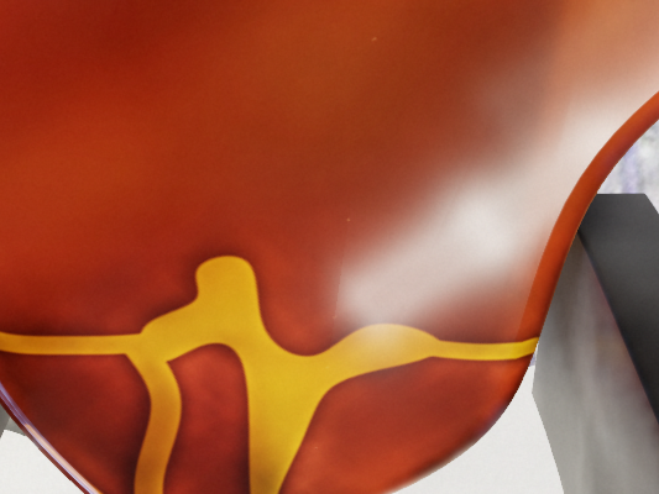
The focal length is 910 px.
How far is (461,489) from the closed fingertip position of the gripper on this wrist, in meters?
0.167

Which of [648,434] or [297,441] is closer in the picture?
[648,434]

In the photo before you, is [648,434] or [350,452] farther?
[350,452]

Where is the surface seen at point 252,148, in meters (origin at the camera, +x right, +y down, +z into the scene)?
(-0.005, -0.007, 0.063)

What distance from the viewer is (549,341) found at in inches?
3.12

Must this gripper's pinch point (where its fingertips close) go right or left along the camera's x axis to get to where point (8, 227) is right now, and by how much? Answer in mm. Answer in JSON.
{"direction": "left", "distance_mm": 19}

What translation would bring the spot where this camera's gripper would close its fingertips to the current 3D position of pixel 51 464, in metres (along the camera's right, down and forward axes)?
(-0.057, 0.043, 0.118)

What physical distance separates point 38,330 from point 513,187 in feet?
0.125

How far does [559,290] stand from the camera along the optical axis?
0.249 ft

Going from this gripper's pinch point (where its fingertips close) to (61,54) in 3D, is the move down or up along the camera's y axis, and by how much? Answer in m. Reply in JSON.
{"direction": "up", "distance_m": 0.018}

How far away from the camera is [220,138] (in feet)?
0.207

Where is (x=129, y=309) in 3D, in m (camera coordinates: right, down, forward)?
(-0.015, 0.005, 0.070)

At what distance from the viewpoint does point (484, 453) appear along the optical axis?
0.230m

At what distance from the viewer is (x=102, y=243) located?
0.067m

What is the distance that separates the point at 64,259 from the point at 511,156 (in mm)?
34

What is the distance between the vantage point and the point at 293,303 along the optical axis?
0.070 m

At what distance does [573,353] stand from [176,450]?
0.034m

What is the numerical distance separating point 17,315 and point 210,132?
22mm

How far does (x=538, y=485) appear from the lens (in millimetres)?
235

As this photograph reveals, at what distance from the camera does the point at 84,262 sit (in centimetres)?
6.8

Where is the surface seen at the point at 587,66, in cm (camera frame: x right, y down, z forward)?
(1.7, -1.2, 6.0)

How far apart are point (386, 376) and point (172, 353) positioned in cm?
1.7

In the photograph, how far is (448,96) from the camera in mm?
61
